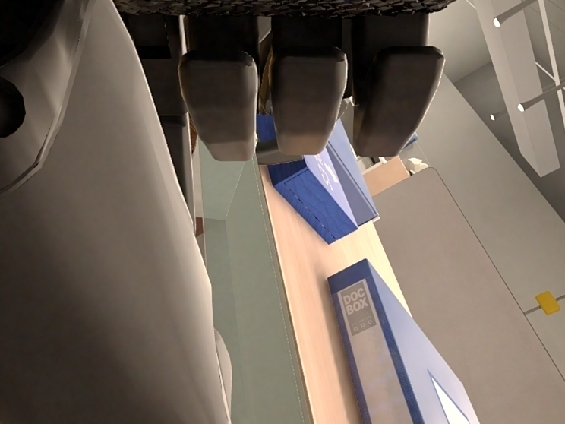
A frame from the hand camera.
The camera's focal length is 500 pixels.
1. Judging from the image, how far is the spot at pixel x=133, y=311 from the blue folder at x=390, y=358? Roughly is fine.
29 cm
2. Relative to the camera, is the spot at pixel x=506, y=305 nearer than the spot at pixel x=179, y=380? Answer yes or no.
no
3. Say the depth of the blue folder at x=390, y=358. Roughly is fine.
31 cm
4. Looking at this photo, is the spot at pixel x=409, y=255 or the spot at pixel x=360, y=67 farther from where the picture was taken?
the spot at pixel x=409, y=255
